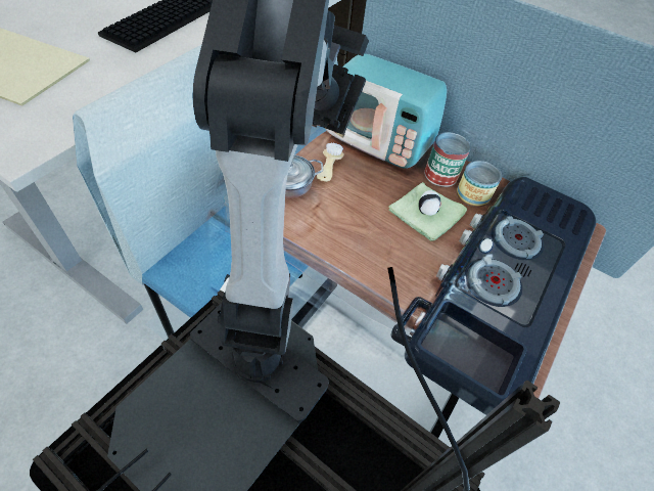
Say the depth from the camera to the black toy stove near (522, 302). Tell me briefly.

69.3 centimetres or so.

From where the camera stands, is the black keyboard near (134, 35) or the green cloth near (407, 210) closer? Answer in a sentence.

The closer one is the green cloth.

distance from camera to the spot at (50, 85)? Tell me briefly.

Close to 101.7 centimetres.

